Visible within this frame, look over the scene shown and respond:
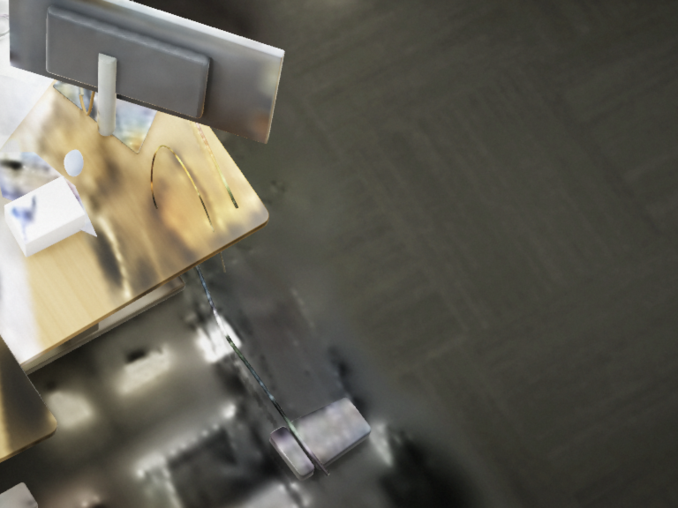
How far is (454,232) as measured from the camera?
545.0cm

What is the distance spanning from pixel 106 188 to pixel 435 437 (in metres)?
1.117

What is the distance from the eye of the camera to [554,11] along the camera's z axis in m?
5.742

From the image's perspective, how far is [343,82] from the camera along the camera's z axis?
5.597 metres

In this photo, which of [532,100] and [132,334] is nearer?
[132,334]

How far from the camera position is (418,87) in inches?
220.88

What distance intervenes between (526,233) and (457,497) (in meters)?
0.722

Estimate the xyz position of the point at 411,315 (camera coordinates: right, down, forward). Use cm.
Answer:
(17.8, 15.0, 534.6)

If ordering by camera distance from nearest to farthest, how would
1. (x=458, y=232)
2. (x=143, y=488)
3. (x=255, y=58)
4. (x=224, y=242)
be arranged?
(x=255, y=58)
(x=224, y=242)
(x=143, y=488)
(x=458, y=232)

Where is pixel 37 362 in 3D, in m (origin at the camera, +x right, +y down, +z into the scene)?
(-0.710, 0.255, 5.165)

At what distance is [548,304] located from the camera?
17.689 ft

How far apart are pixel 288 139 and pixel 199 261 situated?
102.7 centimetres

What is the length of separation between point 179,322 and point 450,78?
97.6cm

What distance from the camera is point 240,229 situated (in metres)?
4.577

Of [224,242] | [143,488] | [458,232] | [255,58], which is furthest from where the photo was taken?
[458,232]

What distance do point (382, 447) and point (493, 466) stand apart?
26.8cm

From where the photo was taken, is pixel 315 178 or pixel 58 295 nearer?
pixel 58 295

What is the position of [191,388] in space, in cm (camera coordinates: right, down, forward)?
(-35.2, 32.0, 521.5)

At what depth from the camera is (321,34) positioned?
5649mm

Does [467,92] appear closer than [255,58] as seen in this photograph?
No

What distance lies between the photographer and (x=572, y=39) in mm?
5713

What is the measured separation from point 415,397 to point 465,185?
589mm

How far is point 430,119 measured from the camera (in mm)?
5576
